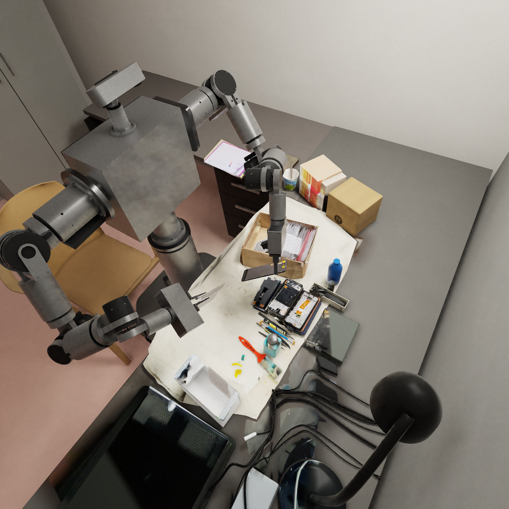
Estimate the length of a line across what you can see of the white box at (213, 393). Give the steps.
Actual size ≈ 22.8 cm
Opposite edges: (182, 365), (233, 412)
Size in the image = √((233 − 182)² + (412 − 365)²) = 69 px
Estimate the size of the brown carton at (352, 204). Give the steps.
Actual size ≈ 20.5 cm
Opposite edges: (338, 225), (366, 186)
Size in the image = √((366 − 338)² + (225 − 186)²) = 48 px
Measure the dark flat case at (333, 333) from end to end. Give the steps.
Actual size ≈ 16.5 cm
Opposite edges: (323, 355), (343, 315)
Size in the image = √((343 − 323)² + (355 − 315)²) = 45 px
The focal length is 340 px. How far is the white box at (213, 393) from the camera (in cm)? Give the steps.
Distance = focal length × actual size / size in the image = 340 × 22.8 / 69 = 112.3 cm
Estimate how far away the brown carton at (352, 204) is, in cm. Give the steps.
Distance = focal length × actual size / size in the image = 340 × 20.5 / 48 = 145.2 cm
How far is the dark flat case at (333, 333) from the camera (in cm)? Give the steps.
Distance = focal length × actual size / size in the image = 340 × 16.5 / 45 = 124.7 cm
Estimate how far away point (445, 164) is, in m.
1.740
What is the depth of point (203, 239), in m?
2.563
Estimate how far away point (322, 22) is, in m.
1.666
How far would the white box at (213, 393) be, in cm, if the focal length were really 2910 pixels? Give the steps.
Distance = focal length × actual size / size in the image = 2910 × 22.8 / 69 = 961.6 cm
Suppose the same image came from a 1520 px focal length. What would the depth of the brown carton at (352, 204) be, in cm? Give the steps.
Distance = focal length × actual size / size in the image = 1520 × 20.5 / 48 = 649.2 cm
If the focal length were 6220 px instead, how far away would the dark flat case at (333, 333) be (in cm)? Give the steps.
Distance = focal length × actual size / size in the image = 6220 × 16.5 / 45 = 2280.7 cm
